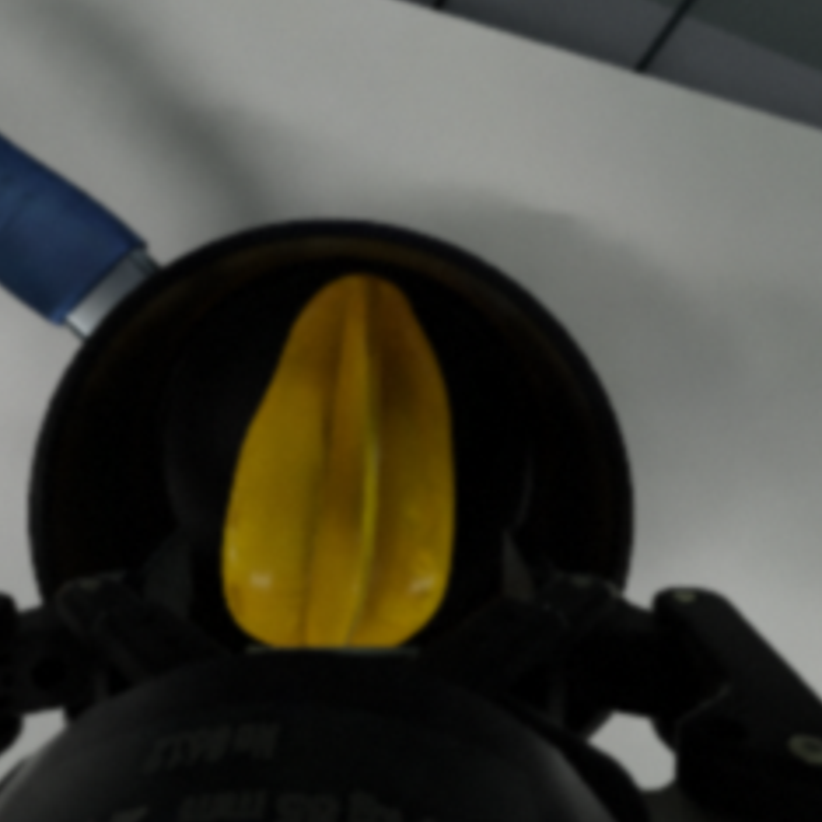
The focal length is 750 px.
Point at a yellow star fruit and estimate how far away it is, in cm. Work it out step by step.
Location: (309, 543)
Edge pixels: (237, 459), (451, 459)
Size in pixels = 451 - 237 = 214 px
Actual size ≈ 7.1 cm
Depth = focal length * actual size / size in pixels = 750 * 7.1 / 214 = 24.9 cm
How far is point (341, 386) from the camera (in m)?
0.246
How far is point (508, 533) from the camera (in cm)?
18.5
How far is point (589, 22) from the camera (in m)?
1.033
